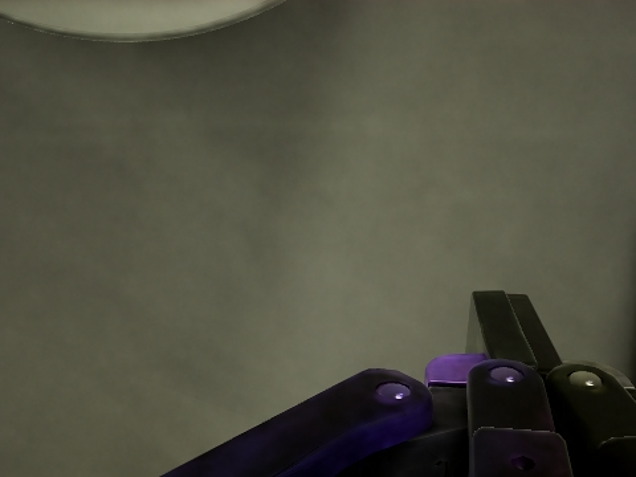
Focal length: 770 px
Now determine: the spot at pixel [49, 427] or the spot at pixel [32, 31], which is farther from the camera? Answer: The spot at pixel [49, 427].
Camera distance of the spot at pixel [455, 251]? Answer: 10.2 inches.
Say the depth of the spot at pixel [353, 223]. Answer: 10.2 inches.
